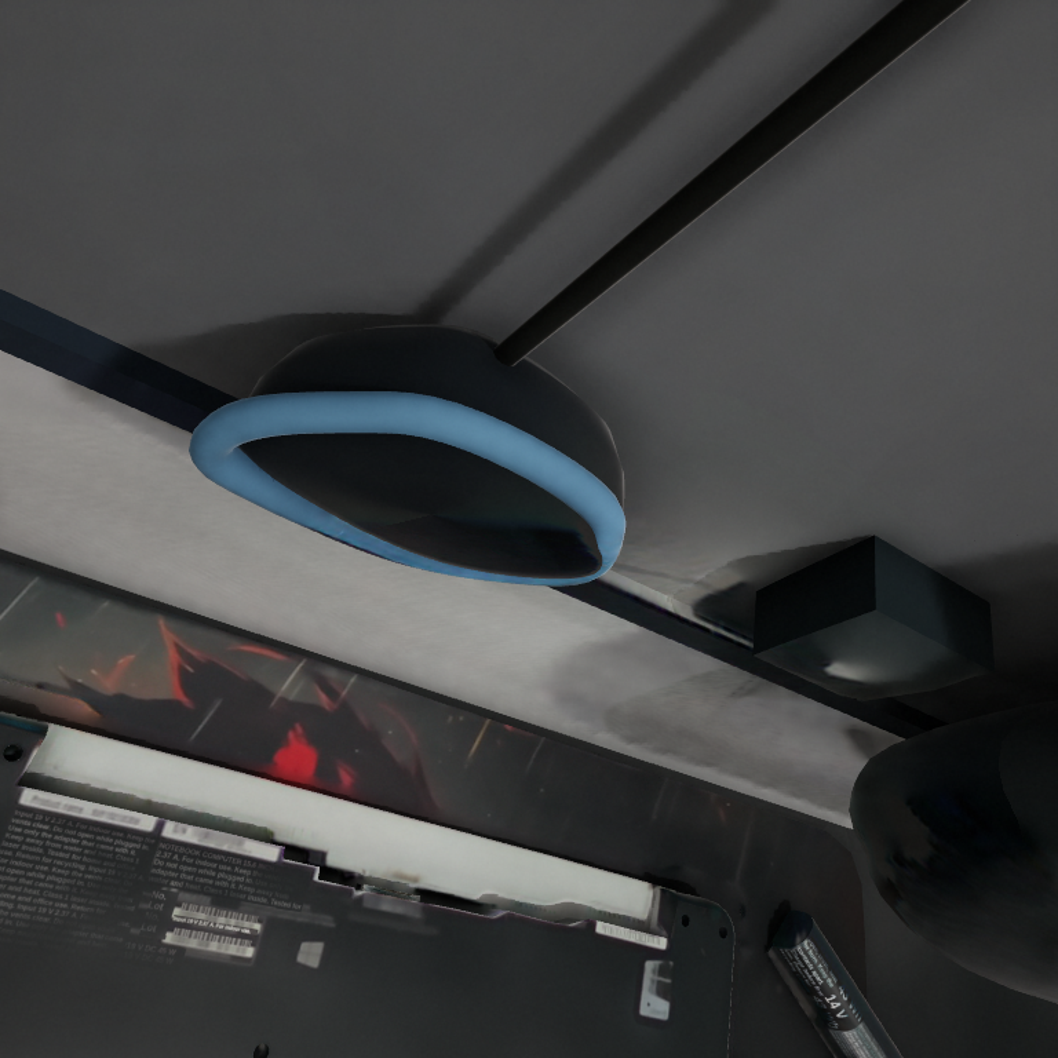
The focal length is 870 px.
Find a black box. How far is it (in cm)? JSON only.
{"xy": [885, 635], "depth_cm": 19.3}
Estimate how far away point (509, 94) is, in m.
0.110
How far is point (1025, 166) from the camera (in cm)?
10.7
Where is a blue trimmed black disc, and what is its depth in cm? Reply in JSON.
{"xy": [310, 436], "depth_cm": 13.4}
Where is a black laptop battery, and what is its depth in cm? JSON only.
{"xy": [835, 1017], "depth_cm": 45.3}
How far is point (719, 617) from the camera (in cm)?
25.0
